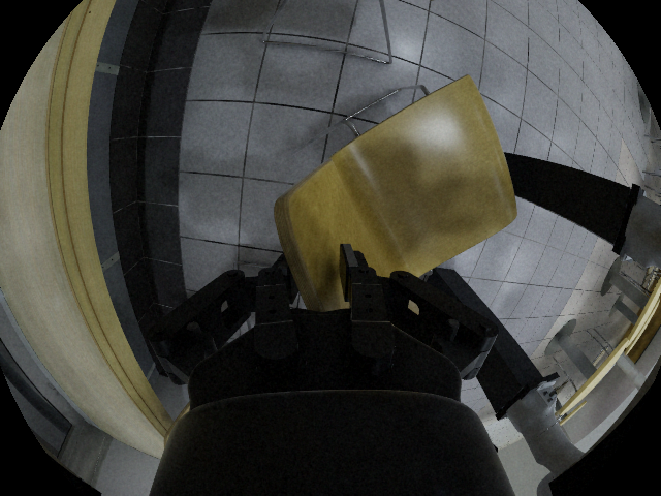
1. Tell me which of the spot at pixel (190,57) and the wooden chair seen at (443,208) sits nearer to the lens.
The wooden chair seen at (443,208) is closer to the camera.
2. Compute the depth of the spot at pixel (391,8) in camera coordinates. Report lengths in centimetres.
The depth is 60.6 centimetres.
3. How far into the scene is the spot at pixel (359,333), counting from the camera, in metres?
0.065 metres, roughly.
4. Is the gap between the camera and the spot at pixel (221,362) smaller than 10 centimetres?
Yes
